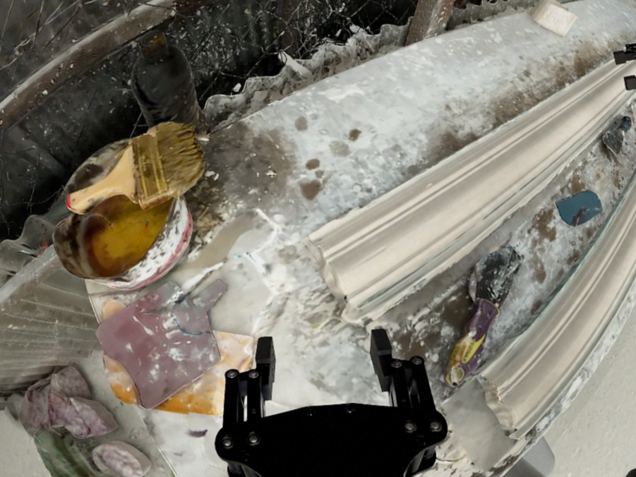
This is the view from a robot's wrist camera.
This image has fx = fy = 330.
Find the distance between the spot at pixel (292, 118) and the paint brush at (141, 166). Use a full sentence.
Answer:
The 3D distance between the spot at pixel (292, 118) and the paint brush at (141, 166) comes to 0.206 m.
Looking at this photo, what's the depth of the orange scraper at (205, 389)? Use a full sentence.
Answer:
The orange scraper at (205, 389) has a depth from the camera of 0.300 m.
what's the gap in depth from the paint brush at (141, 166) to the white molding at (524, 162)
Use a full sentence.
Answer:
Subtracting the depth of the paint brush at (141, 166) from that of the white molding at (524, 162) gives 0.081 m.
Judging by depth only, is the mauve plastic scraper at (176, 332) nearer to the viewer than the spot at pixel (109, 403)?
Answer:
Yes
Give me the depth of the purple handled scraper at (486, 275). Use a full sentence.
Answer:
The purple handled scraper at (486, 275) sits 0.339 m from the camera.
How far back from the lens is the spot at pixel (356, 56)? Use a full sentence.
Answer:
The camera sees the spot at pixel (356, 56) at a depth of 0.542 m.
